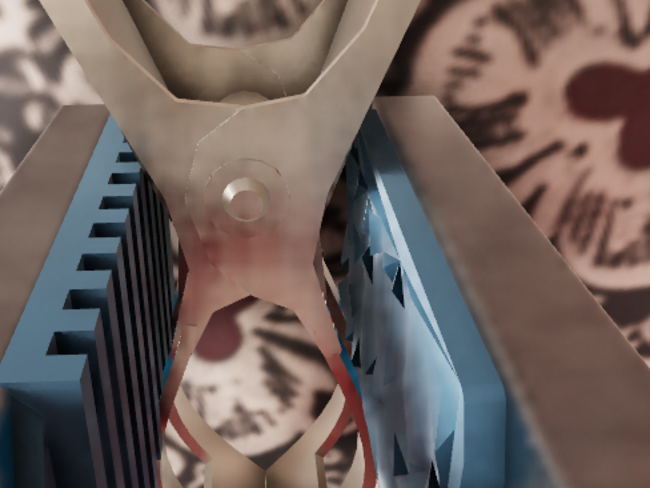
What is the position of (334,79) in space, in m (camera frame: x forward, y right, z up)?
(0.055, 0.001, 0.011)

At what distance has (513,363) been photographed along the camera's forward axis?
0.04 m

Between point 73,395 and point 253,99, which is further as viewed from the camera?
point 253,99

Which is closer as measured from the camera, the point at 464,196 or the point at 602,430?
the point at 602,430

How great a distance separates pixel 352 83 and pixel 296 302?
18 millimetres

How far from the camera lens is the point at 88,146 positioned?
0.06 meters

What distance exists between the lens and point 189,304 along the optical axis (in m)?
0.06

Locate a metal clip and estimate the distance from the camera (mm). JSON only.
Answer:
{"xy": [232, 203], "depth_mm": 57}

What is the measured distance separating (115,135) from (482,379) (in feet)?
0.13

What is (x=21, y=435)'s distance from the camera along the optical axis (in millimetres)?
36

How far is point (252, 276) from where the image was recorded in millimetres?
61

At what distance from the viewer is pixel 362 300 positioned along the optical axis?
6.8 centimetres

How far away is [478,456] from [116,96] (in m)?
0.03

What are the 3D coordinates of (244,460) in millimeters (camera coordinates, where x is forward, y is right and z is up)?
(92, -9, -25)

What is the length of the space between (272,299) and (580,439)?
0.107 feet

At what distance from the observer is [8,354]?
0.04 metres

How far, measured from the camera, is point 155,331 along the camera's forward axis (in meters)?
0.06
